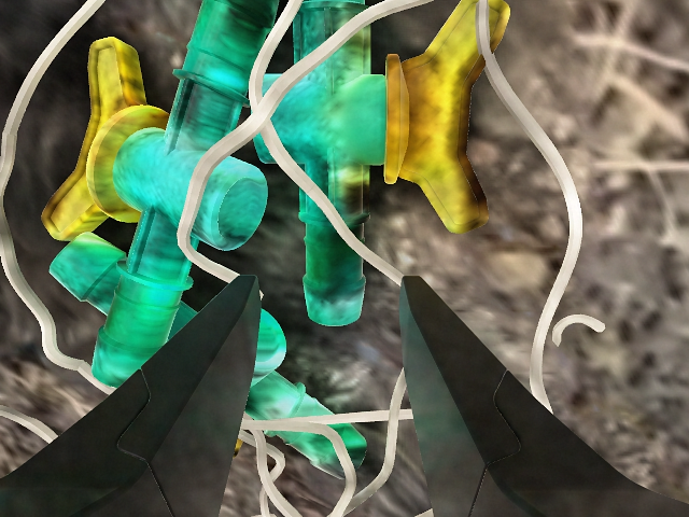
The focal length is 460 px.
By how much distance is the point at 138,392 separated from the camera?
6.8 cm

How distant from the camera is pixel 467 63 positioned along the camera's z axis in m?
0.099

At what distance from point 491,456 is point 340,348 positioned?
0.087 m

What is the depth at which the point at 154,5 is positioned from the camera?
4.52 inches

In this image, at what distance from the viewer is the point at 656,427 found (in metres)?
0.136

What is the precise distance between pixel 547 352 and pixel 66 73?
0.504ft

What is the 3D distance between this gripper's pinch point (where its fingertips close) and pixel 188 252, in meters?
0.032

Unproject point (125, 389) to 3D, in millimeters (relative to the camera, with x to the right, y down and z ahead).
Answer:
(-33, 20, 69)

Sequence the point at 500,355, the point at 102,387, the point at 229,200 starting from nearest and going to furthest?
the point at 229,200, the point at 102,387, the point at 500,355

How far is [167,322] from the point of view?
109mm

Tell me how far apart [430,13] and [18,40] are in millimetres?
102

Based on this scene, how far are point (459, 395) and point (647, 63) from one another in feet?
0.318

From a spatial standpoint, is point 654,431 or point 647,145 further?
point 654,431

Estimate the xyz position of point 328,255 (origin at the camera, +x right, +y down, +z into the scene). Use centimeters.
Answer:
(-0.4, -0.1, 11.0)

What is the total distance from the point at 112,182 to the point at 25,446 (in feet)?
0.375

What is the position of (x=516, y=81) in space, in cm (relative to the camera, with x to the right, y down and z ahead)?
(4.2, -4.3, 11.3)

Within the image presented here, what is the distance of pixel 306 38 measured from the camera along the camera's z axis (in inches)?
3.82

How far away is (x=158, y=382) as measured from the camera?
0.070 meters

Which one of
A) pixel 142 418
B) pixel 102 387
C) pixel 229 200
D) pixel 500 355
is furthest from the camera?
pixel 500 355

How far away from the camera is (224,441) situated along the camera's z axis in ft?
0.277

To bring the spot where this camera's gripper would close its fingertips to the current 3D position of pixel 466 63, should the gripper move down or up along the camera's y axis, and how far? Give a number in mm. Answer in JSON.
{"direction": "up", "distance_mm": 50}

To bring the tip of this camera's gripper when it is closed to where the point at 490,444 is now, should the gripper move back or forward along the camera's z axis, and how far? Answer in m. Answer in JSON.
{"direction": "back", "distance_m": 0.047}

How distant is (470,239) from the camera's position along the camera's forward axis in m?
0.123

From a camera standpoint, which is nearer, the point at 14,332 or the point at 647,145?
the point at 647,145

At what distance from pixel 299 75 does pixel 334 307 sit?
0.054 m

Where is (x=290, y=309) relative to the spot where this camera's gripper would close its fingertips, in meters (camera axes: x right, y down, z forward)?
(-0.013, 0.007, 0.031)
